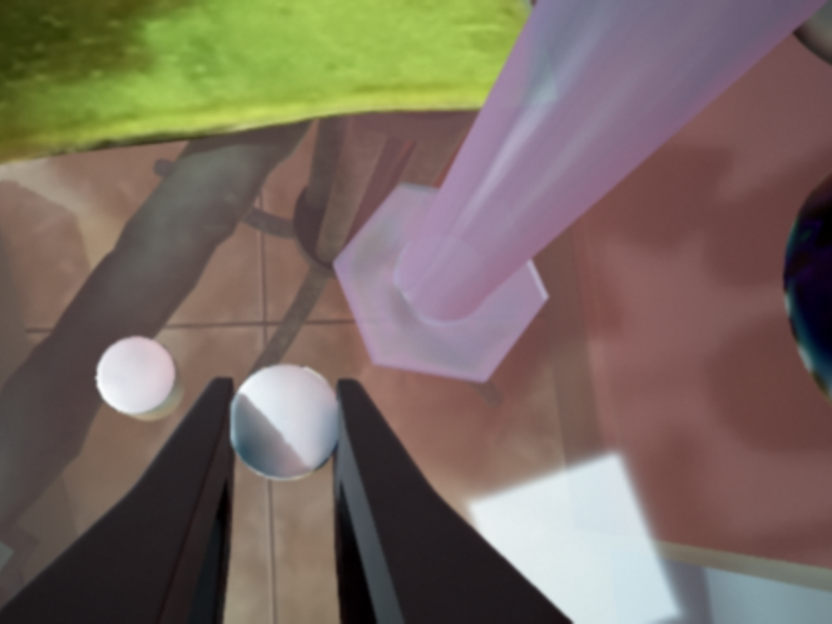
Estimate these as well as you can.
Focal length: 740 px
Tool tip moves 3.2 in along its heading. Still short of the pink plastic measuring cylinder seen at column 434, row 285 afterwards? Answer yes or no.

no

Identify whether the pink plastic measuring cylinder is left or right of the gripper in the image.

right

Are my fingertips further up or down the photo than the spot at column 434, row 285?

down

